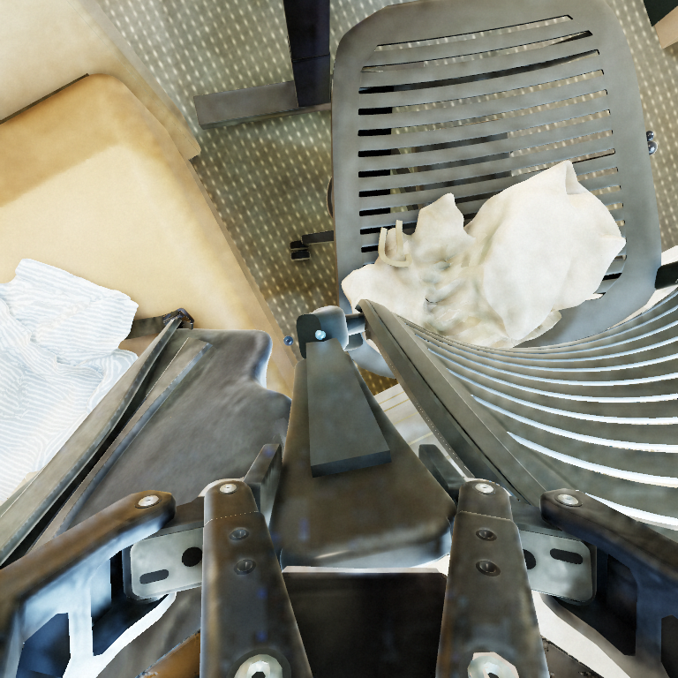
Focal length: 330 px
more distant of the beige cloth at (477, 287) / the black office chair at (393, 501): beige cloth
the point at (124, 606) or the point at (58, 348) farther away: point at (58, 348)
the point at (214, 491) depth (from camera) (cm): 8.7
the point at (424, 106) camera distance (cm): 85.5
